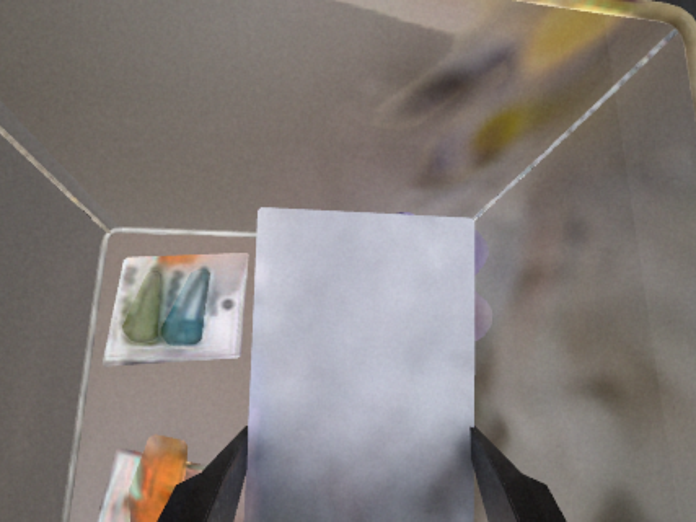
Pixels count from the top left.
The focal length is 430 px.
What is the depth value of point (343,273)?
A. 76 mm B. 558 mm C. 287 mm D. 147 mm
D
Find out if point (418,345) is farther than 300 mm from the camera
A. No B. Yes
A
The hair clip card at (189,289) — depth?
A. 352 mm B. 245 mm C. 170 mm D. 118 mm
B
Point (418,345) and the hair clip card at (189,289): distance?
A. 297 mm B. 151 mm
B
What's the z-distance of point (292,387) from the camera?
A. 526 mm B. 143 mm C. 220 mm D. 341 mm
B
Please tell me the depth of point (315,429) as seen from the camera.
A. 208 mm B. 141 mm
B
